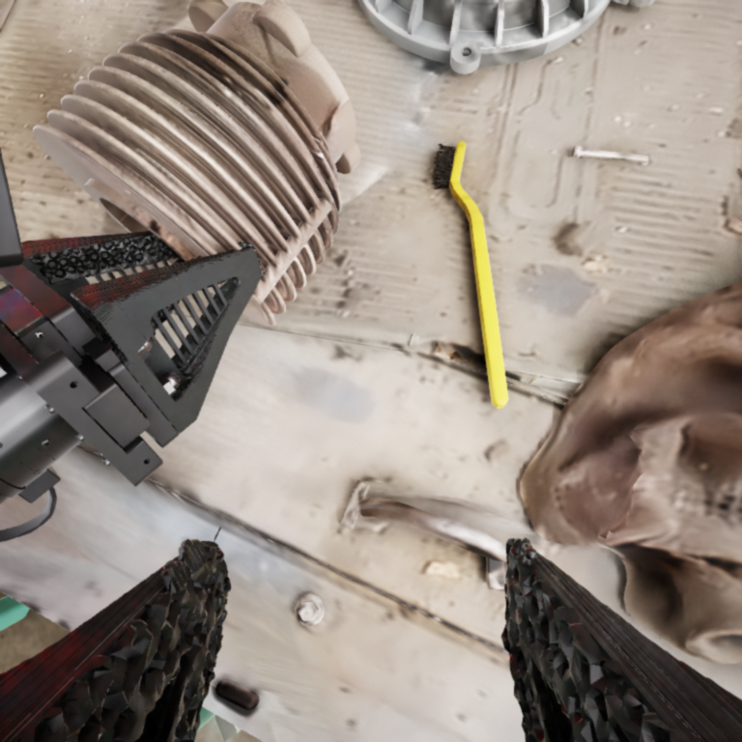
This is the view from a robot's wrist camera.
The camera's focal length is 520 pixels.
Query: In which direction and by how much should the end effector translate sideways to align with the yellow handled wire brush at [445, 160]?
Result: Around 0.046m right.
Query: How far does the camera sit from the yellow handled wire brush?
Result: Somewhere near 0.326m.
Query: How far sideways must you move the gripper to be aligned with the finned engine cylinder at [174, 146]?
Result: 0.081m left, roughly.
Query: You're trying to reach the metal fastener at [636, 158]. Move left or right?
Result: Right, no doubt.
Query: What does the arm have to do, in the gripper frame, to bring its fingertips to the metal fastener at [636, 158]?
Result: Go 0.163m right, 0.064m up and 0.273m forward.
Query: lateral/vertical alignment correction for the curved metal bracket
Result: Go 0.063m right and 0.128m down.
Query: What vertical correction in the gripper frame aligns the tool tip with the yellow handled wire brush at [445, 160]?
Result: Move the gripper 0.063m up.
